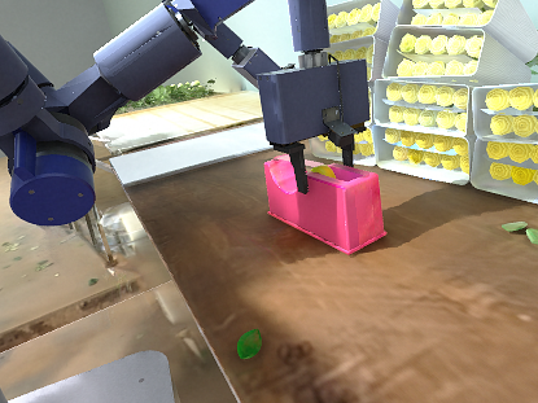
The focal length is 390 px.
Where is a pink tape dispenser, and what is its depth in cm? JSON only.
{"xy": [341, 218], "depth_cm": 49.2}
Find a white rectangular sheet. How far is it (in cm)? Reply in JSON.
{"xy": [126, 166], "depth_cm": 102.4}
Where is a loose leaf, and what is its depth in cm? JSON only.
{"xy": [245, 342], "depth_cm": 36.1}
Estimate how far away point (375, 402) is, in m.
0.296
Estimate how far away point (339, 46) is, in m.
0.862
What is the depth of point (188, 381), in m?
1.333
